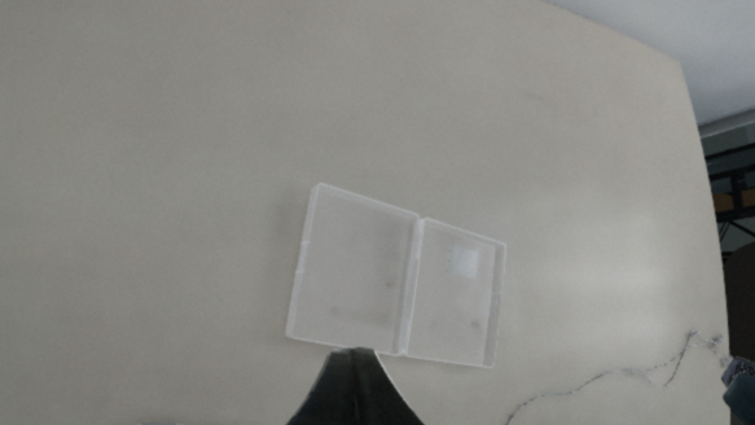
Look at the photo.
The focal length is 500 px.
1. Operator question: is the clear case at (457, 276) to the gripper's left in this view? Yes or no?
no
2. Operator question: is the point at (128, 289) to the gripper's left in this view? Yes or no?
yes
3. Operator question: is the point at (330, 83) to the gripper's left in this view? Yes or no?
yes
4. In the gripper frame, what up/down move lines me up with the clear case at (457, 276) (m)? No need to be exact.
down 0.10
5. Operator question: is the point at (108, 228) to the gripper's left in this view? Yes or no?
yes
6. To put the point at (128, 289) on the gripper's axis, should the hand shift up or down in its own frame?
down
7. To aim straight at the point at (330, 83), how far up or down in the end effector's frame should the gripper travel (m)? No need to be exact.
up 0.05
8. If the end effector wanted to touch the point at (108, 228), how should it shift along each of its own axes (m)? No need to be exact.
left 0.15, then down 0.02, then forward 0.17
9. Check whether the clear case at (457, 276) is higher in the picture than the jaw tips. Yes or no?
yes
